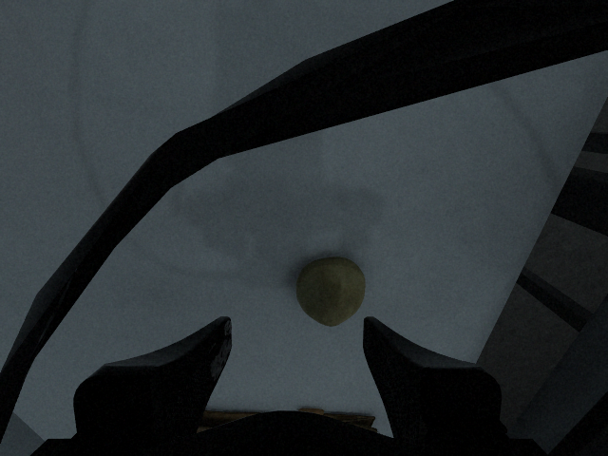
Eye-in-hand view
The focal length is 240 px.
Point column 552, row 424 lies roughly thirty-one centimetres from the fingertips.
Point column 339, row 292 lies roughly five centimetres from the fingertips.
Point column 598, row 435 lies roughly twenty-eight centimetres from the fingertips.
